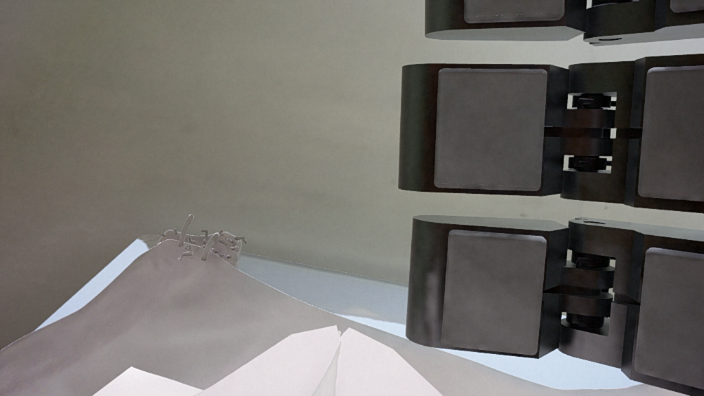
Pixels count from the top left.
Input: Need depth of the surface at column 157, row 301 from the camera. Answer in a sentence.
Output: Relative to the camera, the surface at column 157, row 301 sits at a depth of 30.3 cm.
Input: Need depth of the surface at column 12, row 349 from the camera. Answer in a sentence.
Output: Relative to the camera, the surface at column 12, row 349 sits at a depth of 26.8 cm.
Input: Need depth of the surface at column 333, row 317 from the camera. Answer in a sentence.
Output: Relative to the camera, the surface at column 333, row 317 sits at a depth of 31.3 cm.
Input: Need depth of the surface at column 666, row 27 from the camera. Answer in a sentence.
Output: Relative to the camera, the surface at column 666, row 27 sits at a depth of 11.4 cm.
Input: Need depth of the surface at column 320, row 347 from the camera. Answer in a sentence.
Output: Relative to the camera, the surface at column 320, row 347 sits at a depth of 11.1 cm.
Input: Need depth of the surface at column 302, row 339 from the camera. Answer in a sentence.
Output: Relative to the camera, the surface at column 302, row 339 sits at a depth of 11.5 cm.
